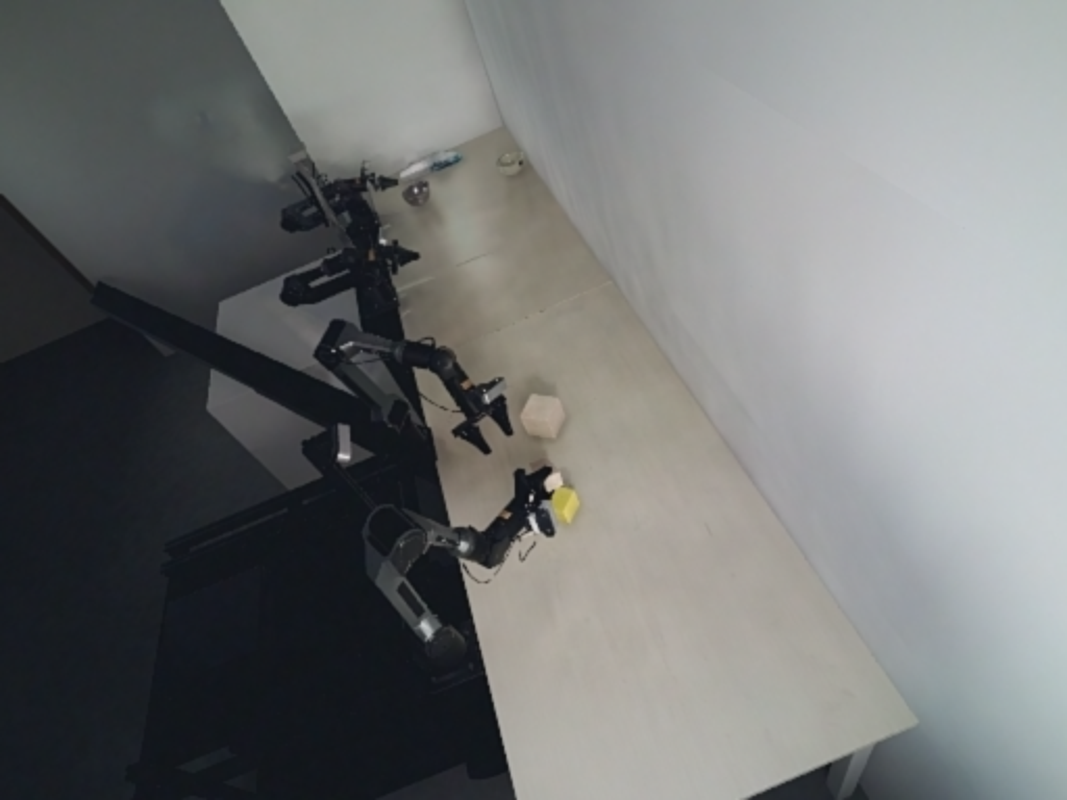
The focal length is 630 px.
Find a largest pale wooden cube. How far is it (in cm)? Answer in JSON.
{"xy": [536, 419], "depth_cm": 162.8}
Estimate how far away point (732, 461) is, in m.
1.477
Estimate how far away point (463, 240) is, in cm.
243.7
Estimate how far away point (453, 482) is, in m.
1.671
